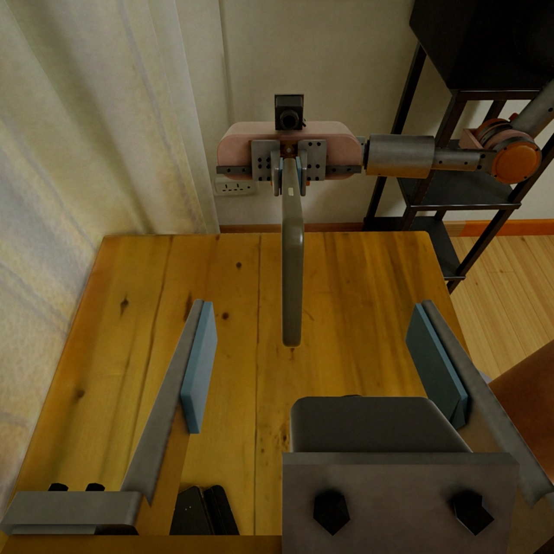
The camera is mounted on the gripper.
<question>How far does the phone at pixel [292, 297] lie from the point of view of this shot (m)?</question>
<answer>0.184 m, roughly.</answer>
<question>Q: distance between the spot at [336, 407] and the phone at pixel [292, 297] (m)?</question>
<answer>0.130 m or so.</answer>
<question>From this vantage point, how far off is the spot at [518, 231] (m)?</question>
<answer>About 1.352 m.</answer>
<question>I want to know how far the spot at [126, 408] is from the camera. Report lengths in m.</question>
<answer>The spot at [126, 408] sits about 0.448 m away.</answer>
<question>How far into the scene is the spot at [189, 416], counting from the camera (m)?</question>
<answer>0.110 m.</answer>
